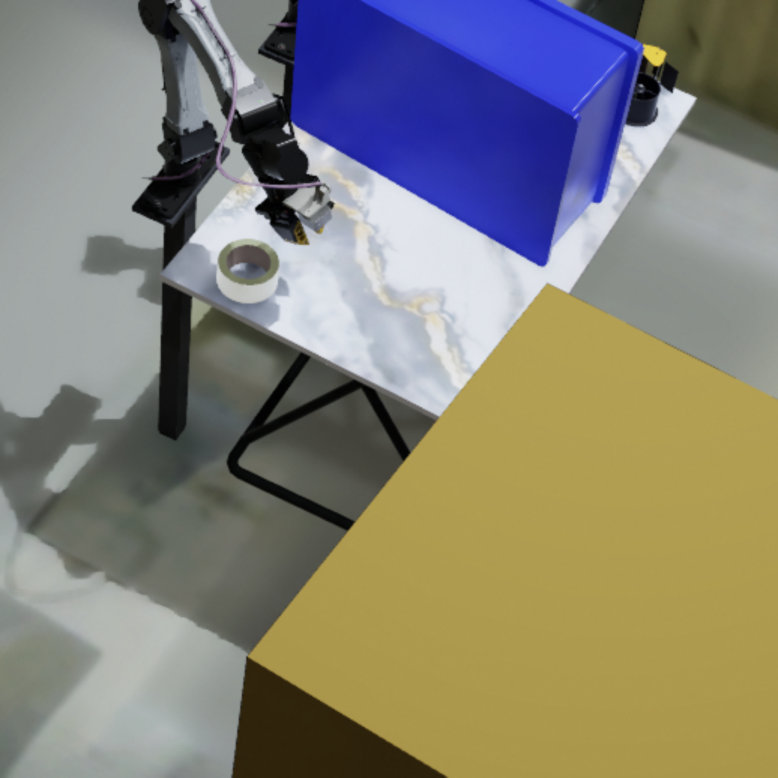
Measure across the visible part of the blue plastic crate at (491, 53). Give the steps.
Actual span ≈ 62.5 cm
Edge pixels: (297, 5), (614, 166)
Span in the image = √((614 − 297)² + (166 − 5)²) = 356 px
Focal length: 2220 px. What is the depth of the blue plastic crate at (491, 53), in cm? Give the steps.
Depth = focal length × actual span / span in the image = 2220 × 62.5 / 356 = 389.7 cm
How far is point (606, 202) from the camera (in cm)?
402.5
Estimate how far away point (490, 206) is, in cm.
387.9
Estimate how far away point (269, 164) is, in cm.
353.9
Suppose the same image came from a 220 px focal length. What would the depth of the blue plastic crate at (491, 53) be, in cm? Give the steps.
Depth = focal length × actual span / span in the image = 220 × 62.5 / 356 = 38.6 cm
